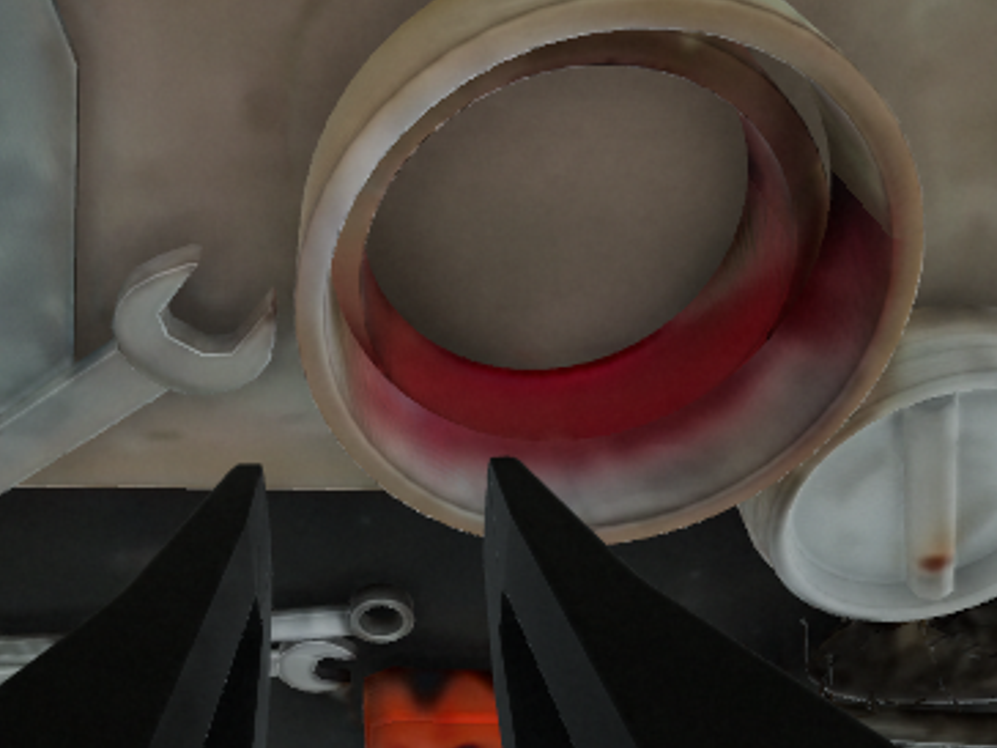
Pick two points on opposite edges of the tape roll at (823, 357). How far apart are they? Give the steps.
Actual size ≈ 8.1 cm
Edge pixels: (301, 222), (922, 263)
Size in the image = √((922 − 301)² + (263 − 222)²) = 622 px
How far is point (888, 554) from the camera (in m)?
0.225
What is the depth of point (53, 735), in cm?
6.4
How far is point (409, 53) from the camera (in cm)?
13.4
